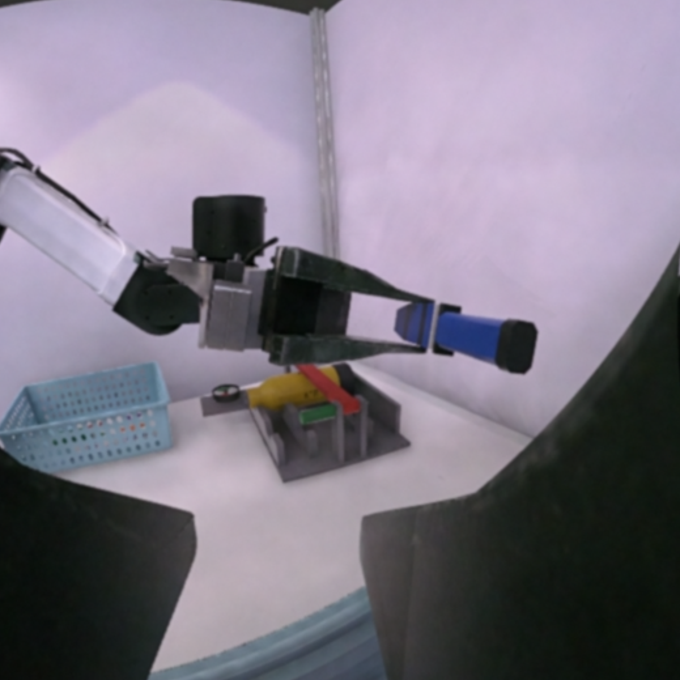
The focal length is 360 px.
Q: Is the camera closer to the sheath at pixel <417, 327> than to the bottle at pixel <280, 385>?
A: Yes
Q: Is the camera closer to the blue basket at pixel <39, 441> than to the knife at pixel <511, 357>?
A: No
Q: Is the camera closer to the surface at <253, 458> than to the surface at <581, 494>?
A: No
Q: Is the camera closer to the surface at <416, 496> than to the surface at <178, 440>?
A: Yes
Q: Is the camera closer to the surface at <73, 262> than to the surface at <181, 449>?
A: Yes
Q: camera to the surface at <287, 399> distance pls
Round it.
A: 0.57 meters
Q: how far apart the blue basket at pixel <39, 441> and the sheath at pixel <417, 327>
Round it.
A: 0.52 meters
